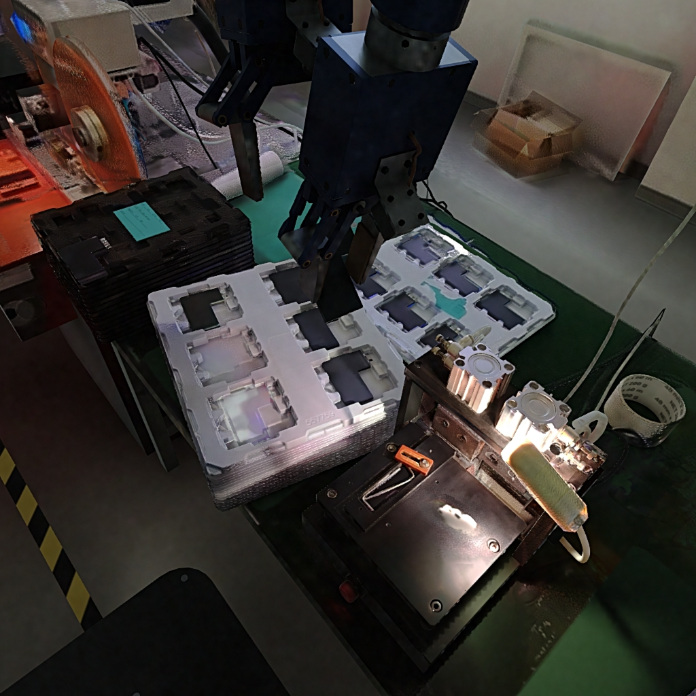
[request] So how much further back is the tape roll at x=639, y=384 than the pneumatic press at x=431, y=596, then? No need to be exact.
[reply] 27 centimetres
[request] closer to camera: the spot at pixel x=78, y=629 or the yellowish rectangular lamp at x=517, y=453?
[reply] the yellowish rectangular lamp at x=517, y=453
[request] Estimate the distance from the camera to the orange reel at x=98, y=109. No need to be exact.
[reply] 91 centimetres
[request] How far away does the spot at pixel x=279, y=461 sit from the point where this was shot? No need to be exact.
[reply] 62 centimetres
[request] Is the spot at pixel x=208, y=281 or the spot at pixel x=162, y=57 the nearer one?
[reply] the spot at pixel x=208, y=281
